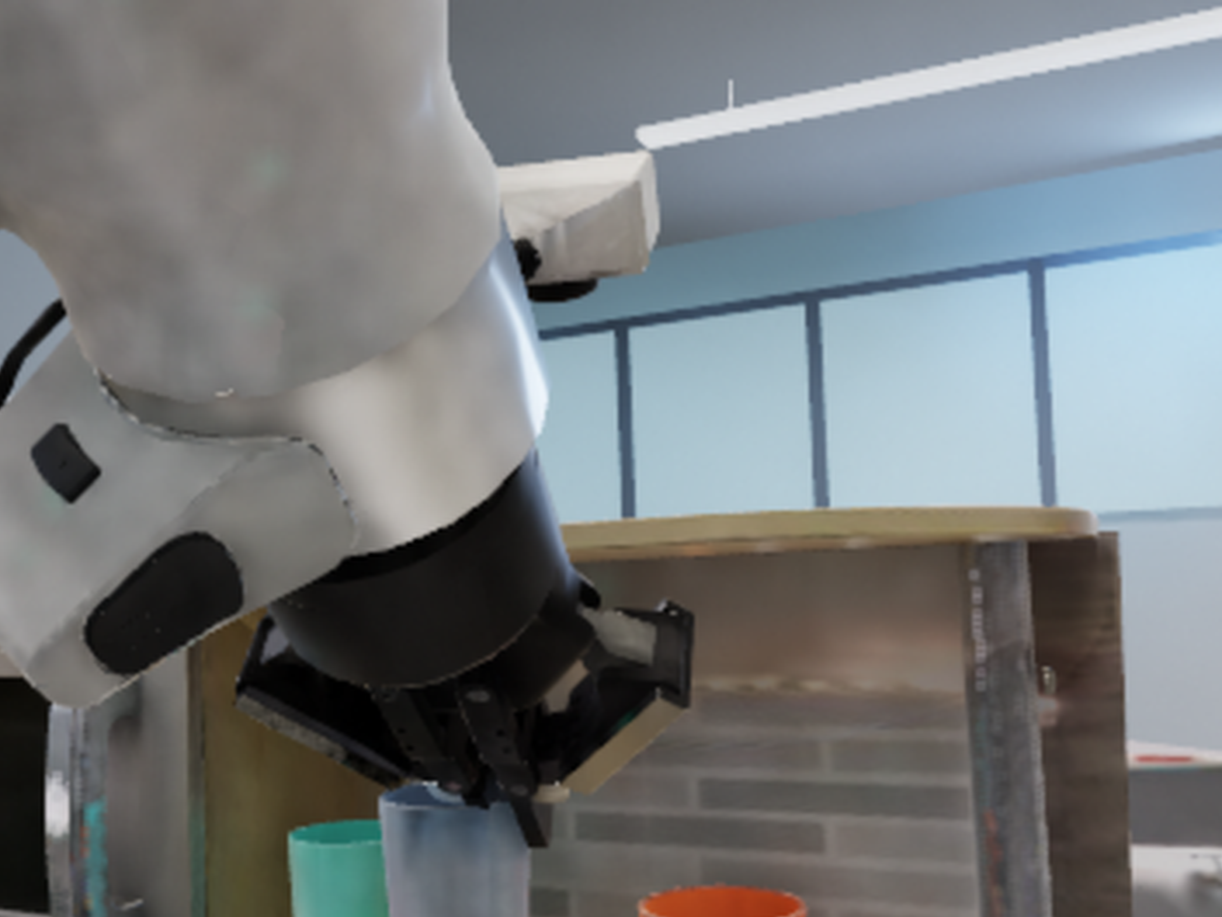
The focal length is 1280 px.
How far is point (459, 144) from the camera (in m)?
0.23
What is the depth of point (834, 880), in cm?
49.7
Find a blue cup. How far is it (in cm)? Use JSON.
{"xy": [442, 859], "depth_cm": 38.7}
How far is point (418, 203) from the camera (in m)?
0.21
